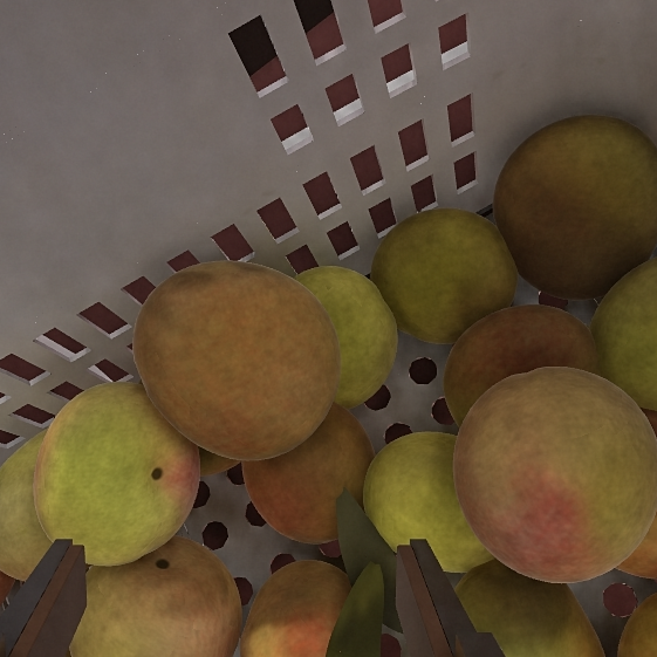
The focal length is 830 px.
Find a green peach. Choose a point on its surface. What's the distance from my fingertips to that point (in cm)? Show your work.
Where the fingertips would meet: at (241, 574), depth ≈ 18.8 cm
Green peach: at (100, 481), depth ≈ 24.2 cm
Forward = object depth - fingertip depth = 24.2 - 18.8 = 5.4 cm
Right of the fingertips ≈ -4.3 cm
Down from the fingertips ≈ -1.0 cm
Distance = √(forward² + right² + down²) = √(5.4² + (-4.3)² + (-1.0)²) = 7.0 cm
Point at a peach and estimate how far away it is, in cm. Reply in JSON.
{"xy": [601, 176], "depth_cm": 26.7}
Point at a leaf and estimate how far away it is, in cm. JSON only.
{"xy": [364, 602], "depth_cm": 26.1}
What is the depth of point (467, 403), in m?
0.27
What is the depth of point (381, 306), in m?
0.29
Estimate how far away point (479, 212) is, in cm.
32.9
